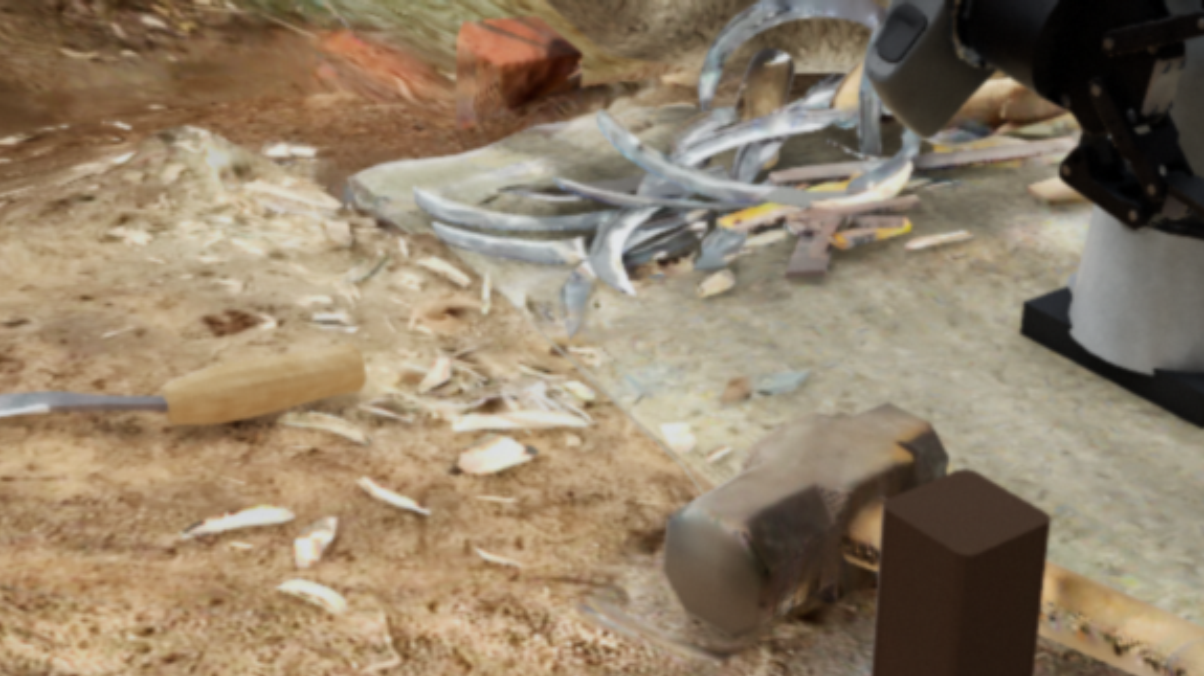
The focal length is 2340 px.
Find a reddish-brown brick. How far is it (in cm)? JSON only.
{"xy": [522, 59], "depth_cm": 200.8}
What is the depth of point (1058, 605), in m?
1.26
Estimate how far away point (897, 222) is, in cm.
177.4
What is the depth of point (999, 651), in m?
0.64
